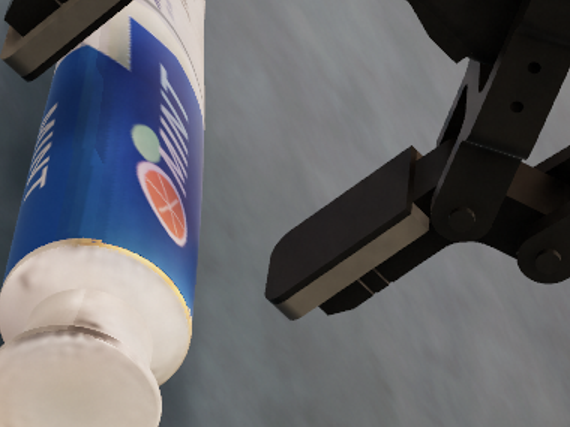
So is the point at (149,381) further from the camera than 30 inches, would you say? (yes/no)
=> no
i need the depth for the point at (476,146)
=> ~20.6 inches
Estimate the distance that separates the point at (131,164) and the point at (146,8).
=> ~2.6 inches
